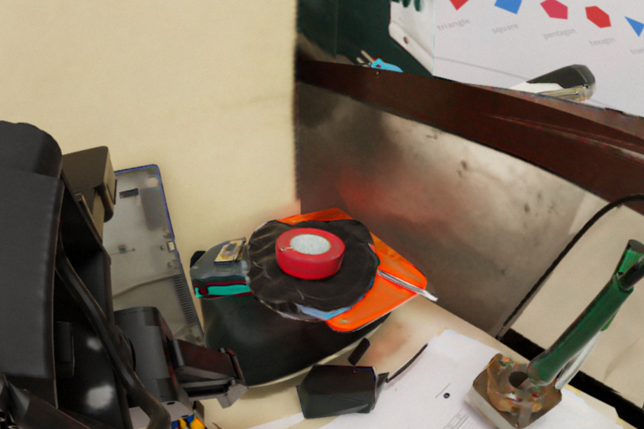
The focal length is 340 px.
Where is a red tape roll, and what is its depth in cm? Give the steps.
Pixel: (319, 249)
Edge pixels: (276, 254), (344, 254)
Span in pixels = 344 − 276 = 68 px
True span ≈ 6.7 cm
Depth = focal length × true span ÷ span in pixels = 340 × 6.7 ÷ 68 = 33.5 cm
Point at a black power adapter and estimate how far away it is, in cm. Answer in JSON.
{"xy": [333, 382], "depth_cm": 30.5}
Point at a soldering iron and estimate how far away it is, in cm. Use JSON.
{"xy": [543, 375], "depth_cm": 21.6}
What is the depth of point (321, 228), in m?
0.419
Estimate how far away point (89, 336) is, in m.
0.113
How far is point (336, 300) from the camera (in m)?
0.292
